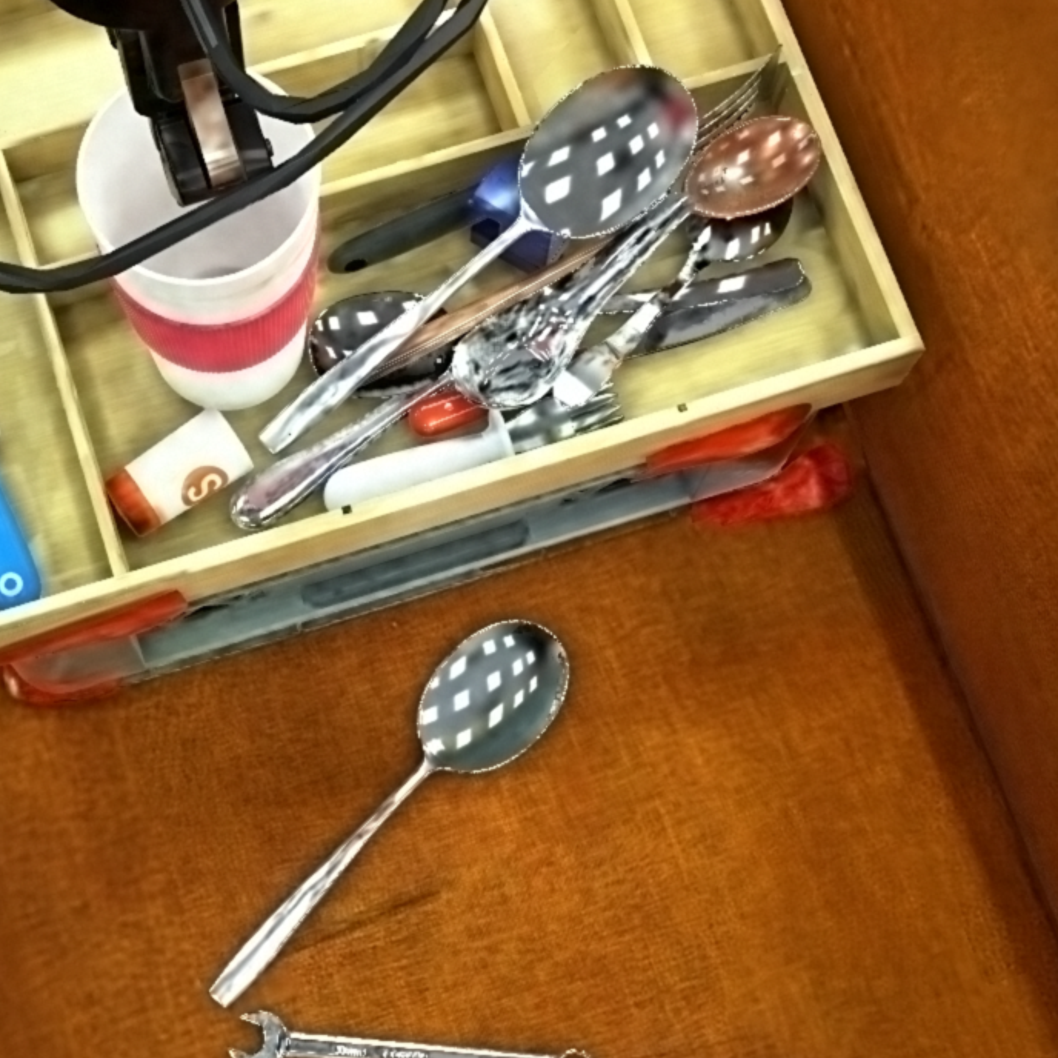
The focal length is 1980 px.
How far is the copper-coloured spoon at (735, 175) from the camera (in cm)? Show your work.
True span ~ 6.2 cm
Edges: (690, 198), (817, 134)
Span in the image = sqrt((817 - 690)**2 + (198 - 134)**2) = 142 px
Distance = focal length * true span / span in the image = 1980 * 6.2 / 142 = 86.5 cm
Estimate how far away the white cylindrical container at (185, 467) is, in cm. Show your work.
True span ~ 6.0 cm
Edges: (118, 512), (235, 435)
Span in the image = sqrt((235 - 118)**2 + (512 - 435)**2) = 140 px
Distance = focal length * true span / span in the image = 1980 * 6.0 / 140 = 84.9 cm
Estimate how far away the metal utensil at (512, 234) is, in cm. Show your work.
True span ~ 23.7 cm
Edges: (267, 449), (684, 85)
Span in the image = sqrt((684 - 267)**2 + (449 - 85)**2) = 554 px
Distance = focal length * true span / span in the image = 1980 * 23.7 / 554 = 84.7 cm
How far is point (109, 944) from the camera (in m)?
0.94
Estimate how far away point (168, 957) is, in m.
0.94
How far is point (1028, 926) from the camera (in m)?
0.94
